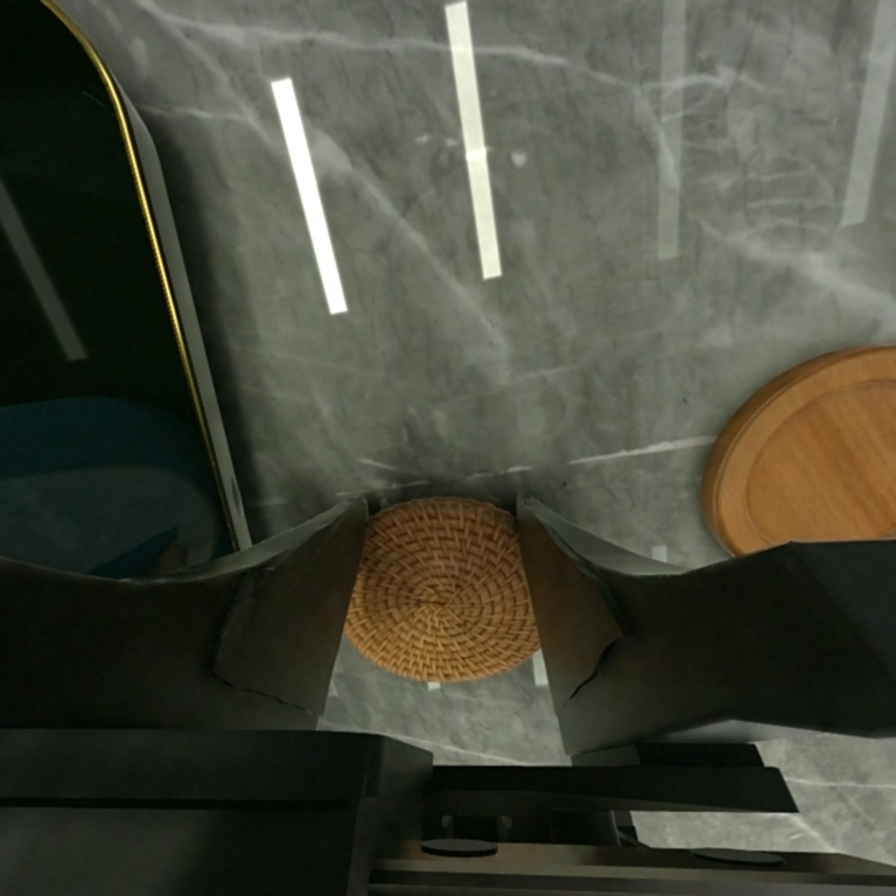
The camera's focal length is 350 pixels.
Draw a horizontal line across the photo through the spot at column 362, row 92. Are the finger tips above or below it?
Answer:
below
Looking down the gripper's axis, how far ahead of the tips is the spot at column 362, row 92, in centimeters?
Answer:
6.7 cm
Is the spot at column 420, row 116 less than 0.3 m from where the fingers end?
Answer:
yes
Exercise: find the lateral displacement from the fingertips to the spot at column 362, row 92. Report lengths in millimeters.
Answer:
left 22 mm
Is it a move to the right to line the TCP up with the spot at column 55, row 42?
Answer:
no
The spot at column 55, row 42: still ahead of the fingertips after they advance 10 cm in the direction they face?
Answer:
no
